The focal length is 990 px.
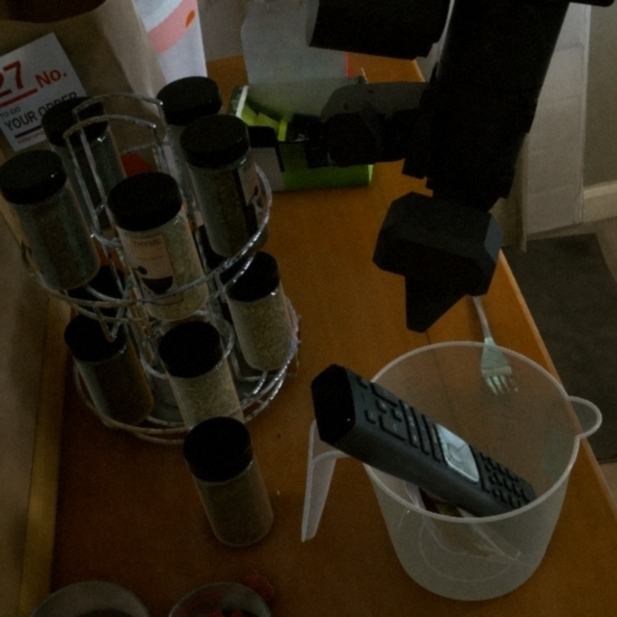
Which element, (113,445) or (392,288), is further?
(392,288)

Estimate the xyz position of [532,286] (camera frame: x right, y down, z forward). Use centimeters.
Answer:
(47.4, -4.6, 209.0)

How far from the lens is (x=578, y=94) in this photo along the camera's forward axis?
1988mm

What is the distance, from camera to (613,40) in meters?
1.942

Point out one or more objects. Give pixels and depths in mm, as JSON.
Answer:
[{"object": "spice jar", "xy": [159, 264], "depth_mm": 612}, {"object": "wire spice rack", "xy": [164, 401], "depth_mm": 782}, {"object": "black remote", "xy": [377, 441], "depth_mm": 546}]

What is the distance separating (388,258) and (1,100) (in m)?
0.374

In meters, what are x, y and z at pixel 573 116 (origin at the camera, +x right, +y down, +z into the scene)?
(0.540, -0.393, 2.020)

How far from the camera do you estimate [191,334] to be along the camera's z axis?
696 mm

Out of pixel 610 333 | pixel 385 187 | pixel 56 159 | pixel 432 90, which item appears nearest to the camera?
pixel 432 90

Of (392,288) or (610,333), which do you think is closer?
(392,288)

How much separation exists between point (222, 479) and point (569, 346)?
1.442 m

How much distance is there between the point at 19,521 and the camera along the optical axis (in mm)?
659

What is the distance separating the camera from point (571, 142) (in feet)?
6.766

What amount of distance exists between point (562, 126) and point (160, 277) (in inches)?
62.32

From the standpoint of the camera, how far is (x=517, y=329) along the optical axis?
0.793 meters

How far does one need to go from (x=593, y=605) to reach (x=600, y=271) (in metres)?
1.566

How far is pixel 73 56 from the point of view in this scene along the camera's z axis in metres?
0.740

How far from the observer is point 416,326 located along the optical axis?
1.939 ft
